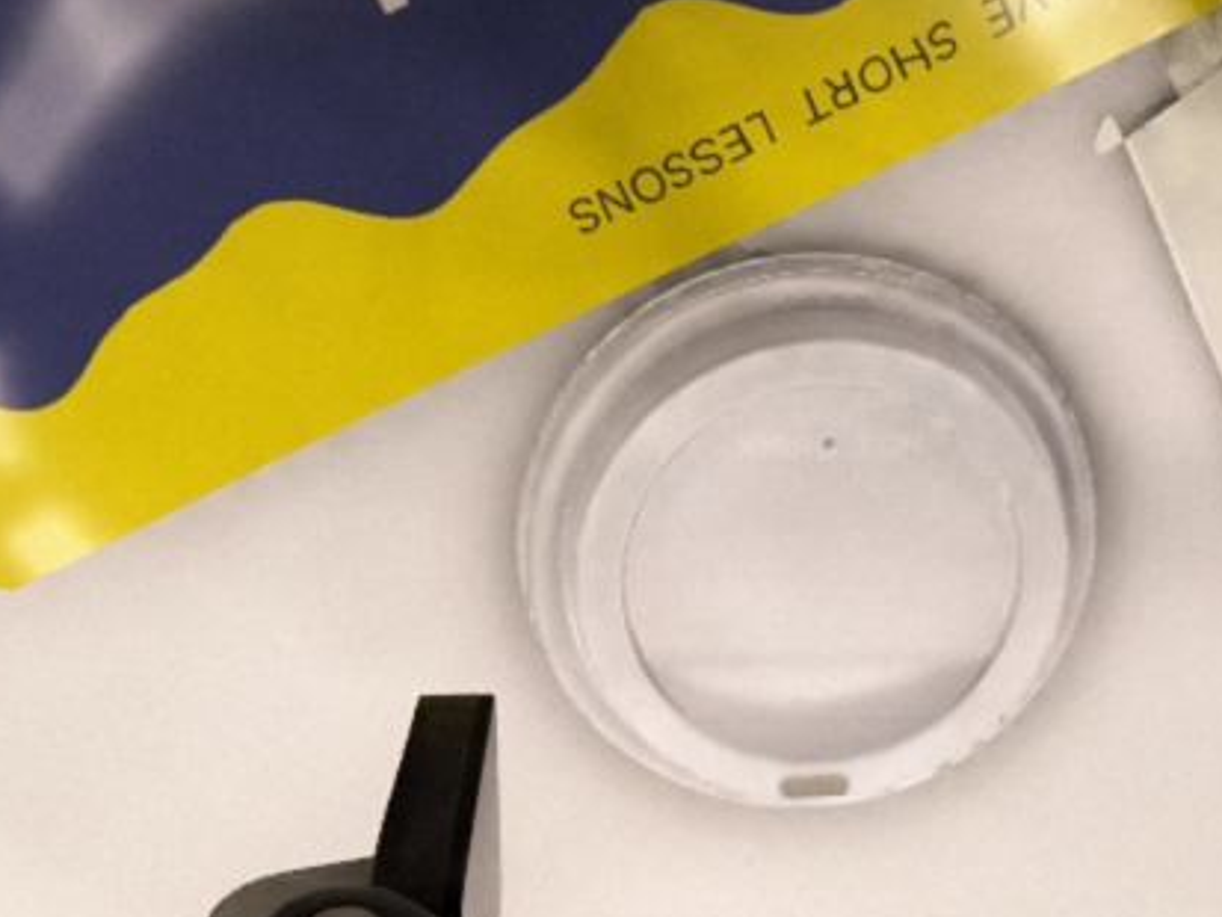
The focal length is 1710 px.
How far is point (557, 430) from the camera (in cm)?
25.9
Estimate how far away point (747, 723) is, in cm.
26.3
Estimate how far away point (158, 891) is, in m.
0.293
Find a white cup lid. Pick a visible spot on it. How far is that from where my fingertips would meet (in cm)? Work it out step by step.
Where the fingertips would meet: pixel (931, 719), depth ≈ 17.2 cm
White cup lid: pixel (705, 501), depth ≈ 25.3 cm
Ahead = object depth - fingertip depth = 25.3 - 17.2 = 8.1 cm
Right of the fingertips ≈ -2.1 cm
Down from the fingertips ≈ -2.2 cm
Straight-line distance = √(ahead² + right² + down²) = √(8.1² + (-2.1)² + (-2.2)²) = 8.7 cm
